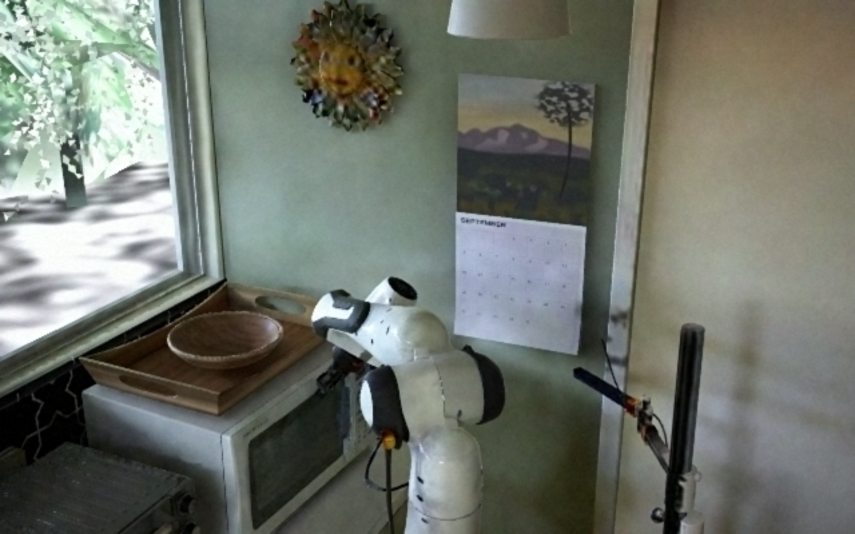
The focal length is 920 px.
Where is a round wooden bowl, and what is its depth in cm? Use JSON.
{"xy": [231, 341], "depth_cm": 210.6}
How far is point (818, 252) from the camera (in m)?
1.815
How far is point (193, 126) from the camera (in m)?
2.344
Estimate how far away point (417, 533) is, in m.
1.346
